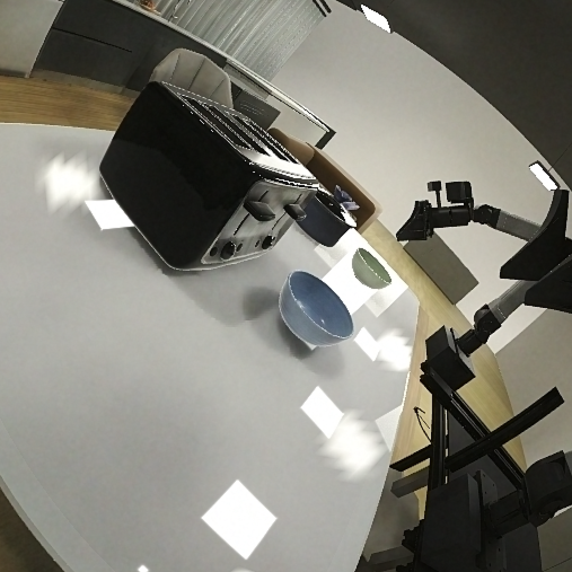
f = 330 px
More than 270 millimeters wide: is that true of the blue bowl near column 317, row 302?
no
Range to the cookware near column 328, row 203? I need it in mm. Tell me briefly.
Looks like 804 millimeters.
